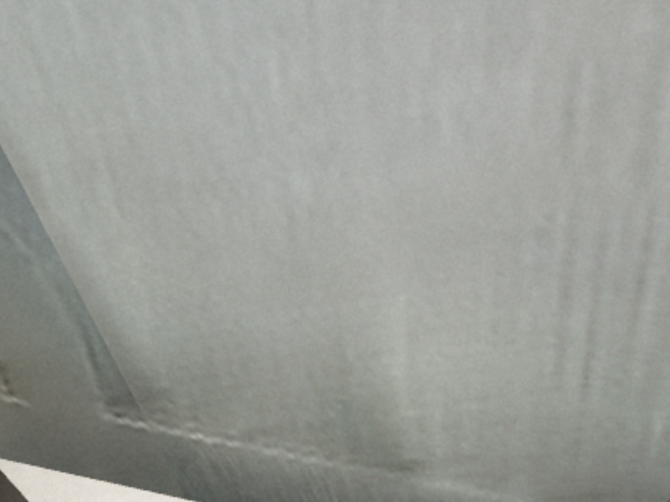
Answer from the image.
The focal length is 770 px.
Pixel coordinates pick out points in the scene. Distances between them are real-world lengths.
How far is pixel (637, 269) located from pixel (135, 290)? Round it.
15 centimetres
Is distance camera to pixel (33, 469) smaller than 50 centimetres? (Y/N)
Y
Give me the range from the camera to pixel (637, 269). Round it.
18 centimetres
